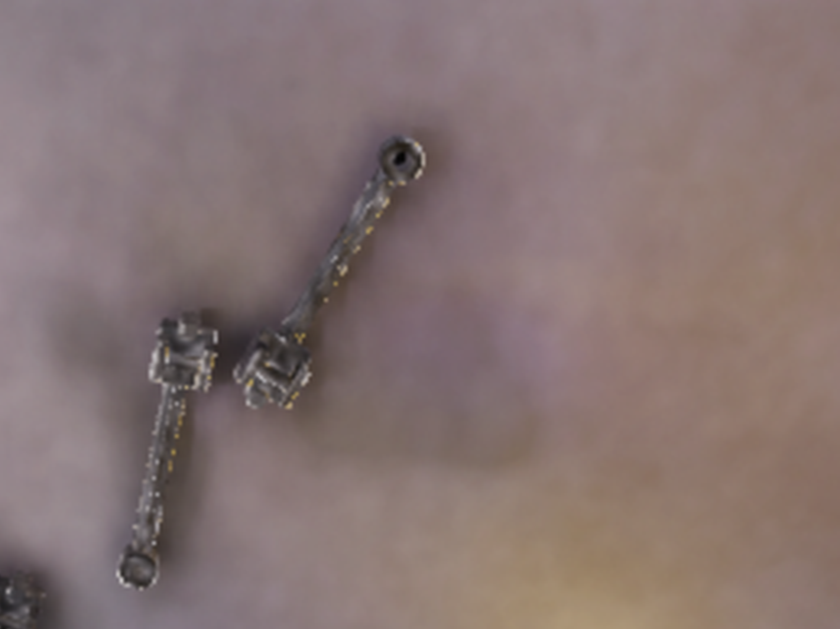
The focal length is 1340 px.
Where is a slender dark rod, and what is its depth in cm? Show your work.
Position in the image: (192, 345)
Edge pixels: (137, 589), (192, 311)
Apparent size = √((192 − 137)² + (589 − 311)²) = 283 px
Real size ≈ 5.1 cm
Distance = focal length × real size / apparent size = 1340 × 5.1 / 283 = 24.1 cm
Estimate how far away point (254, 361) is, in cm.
21.9
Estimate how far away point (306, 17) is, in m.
0.210
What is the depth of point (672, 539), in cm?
24.3
